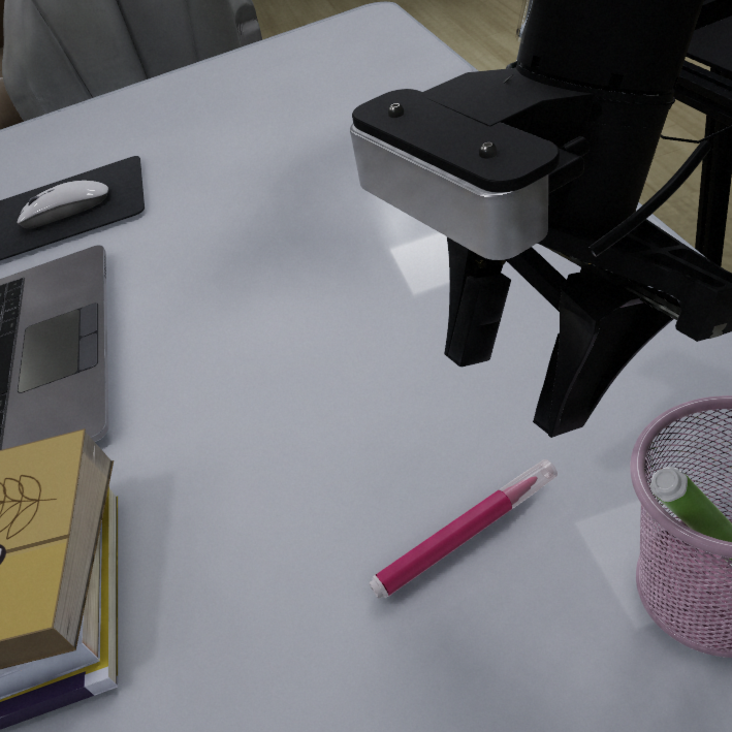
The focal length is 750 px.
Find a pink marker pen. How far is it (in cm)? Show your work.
Pixel: (404, 574)
Edge pixels: (373, 591), (507, 496)
Apparent size = √((507 − 373)² + (591 − 496)²) = 164 px
True size ≈ 9.5 cm
Depth = focal length × true size ÷ apparent size = 750 × 9.5 ÷ 164 = 43.4 cm
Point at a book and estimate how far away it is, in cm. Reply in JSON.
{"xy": [93, 676], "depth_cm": 41.6}
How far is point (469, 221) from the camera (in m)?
0.22
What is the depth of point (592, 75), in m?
0.24
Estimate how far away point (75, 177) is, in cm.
93.8
